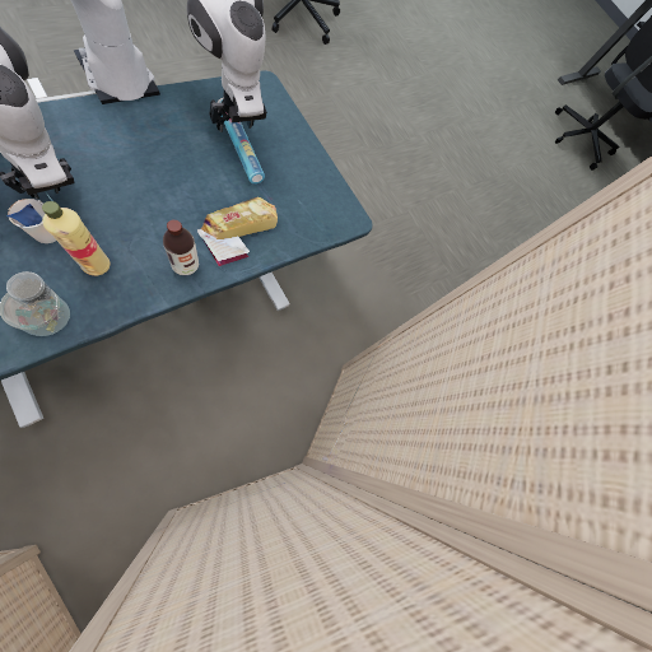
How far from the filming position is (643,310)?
0.343 meters

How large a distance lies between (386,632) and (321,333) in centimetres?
147.0

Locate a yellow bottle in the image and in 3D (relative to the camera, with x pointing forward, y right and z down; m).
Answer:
(87, 259), at (0.760, -0.543, -0.152)

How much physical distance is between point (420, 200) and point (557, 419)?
2.083 meters

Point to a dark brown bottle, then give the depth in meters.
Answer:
(176, 246), 0.763 meters

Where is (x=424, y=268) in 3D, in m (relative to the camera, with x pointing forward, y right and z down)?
(2.042, 0.603, -0.354)

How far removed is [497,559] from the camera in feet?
1.153

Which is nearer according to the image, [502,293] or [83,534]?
[502,293]

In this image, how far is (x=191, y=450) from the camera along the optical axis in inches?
56.08

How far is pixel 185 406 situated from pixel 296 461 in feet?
1.805

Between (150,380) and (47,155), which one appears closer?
(47,155)

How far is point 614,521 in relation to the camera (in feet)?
0.937

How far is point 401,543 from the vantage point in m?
0.458

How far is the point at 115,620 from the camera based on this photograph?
1.488 ft

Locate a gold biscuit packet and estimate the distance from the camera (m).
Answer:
(229, 227), 0.906 m

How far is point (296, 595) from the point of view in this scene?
0.393 m

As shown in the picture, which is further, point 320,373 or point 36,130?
point 320,373

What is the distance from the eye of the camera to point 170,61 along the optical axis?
2036 mm

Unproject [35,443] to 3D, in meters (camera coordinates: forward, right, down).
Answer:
(1.296, -1.129, 0.457)

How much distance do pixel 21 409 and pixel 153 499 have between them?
61.7 centimetres
